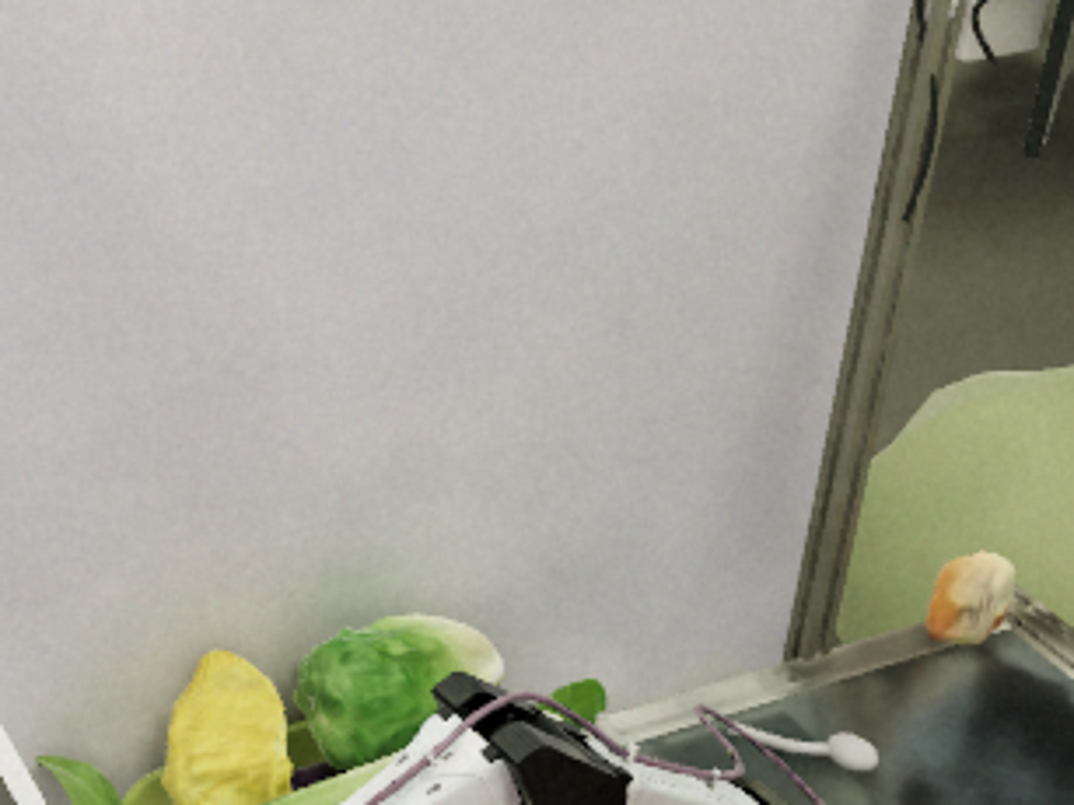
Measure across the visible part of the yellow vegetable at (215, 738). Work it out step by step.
Physical size ≈ 8.7 cm
Endpoints: (168, 752), (282, 719)
Size in the image = √((282 − 168)² + (752 − 719)²) = 119 px
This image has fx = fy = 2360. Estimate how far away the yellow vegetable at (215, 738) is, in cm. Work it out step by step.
Distance from the camera = focal length × physical size ÷ size in the image = 2360 × 8.7 ÷ 119 = 172.5 cm
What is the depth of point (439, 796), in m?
1.439
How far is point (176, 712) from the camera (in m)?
1.733
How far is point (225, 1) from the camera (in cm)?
148.6
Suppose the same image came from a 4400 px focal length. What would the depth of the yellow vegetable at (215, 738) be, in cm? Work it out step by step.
Distance from the camera = focal length × physical size ÷ size in the image = 4400 × 8.7 ÷ 119 = 321.7 cm
